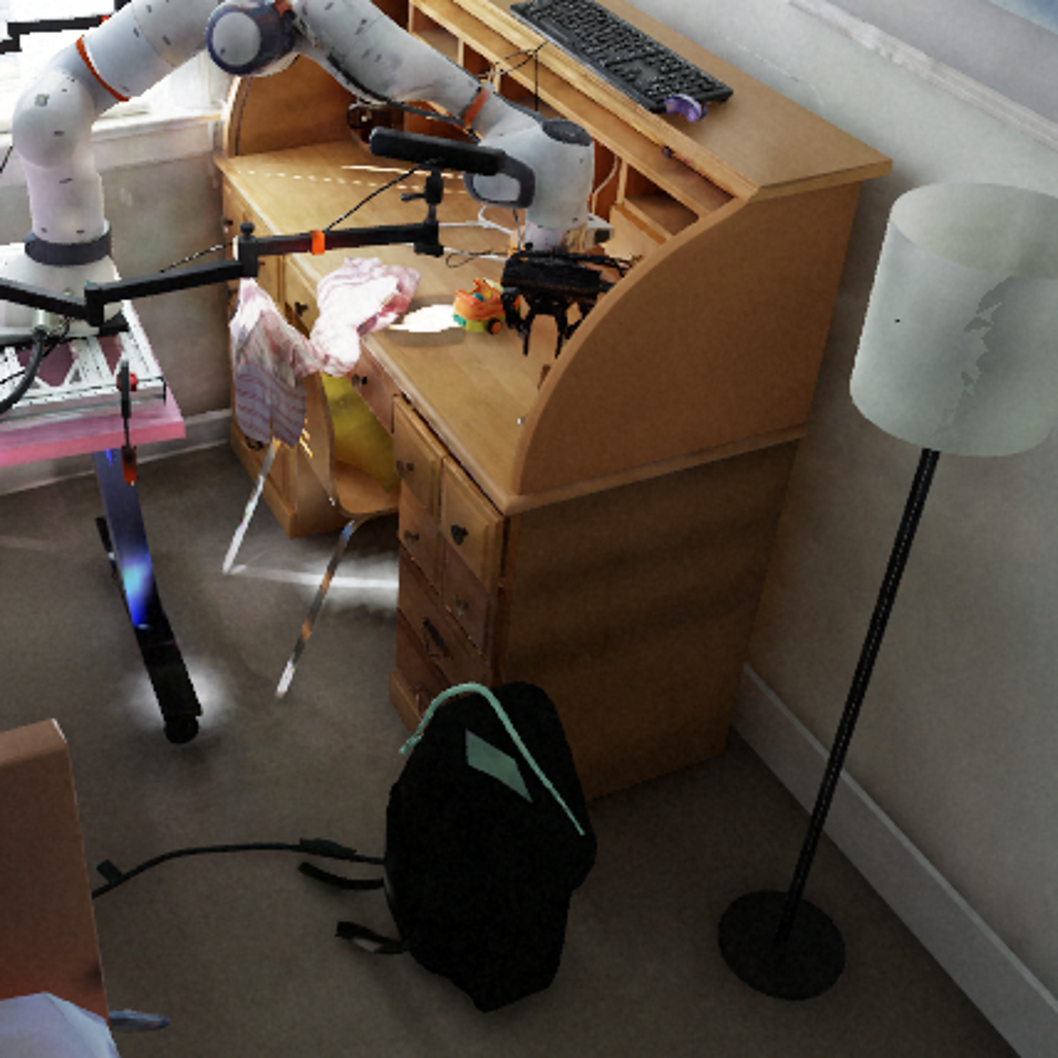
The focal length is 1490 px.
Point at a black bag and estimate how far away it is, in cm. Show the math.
Position in the image: (459, 870)
Edges: (402, 953), (569, 745)
Span in pixels = sqrt((569 - 402)^2 + (953 - 745)^2) = 267 px
Actual span: about 40.2 cm
Distance from the camera = focal length * actual span / span in pixels = 1490 * 40.2 / 267 = 224.3 cm
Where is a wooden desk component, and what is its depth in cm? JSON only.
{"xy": [675, 184], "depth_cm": 205.6}
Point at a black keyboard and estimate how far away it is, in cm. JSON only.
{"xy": [662, 75], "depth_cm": 218.5}
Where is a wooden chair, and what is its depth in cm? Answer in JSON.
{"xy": [348, 489], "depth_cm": 264.9}
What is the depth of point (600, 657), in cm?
238.7
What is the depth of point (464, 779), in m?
2.124
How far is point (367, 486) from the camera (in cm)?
266.2
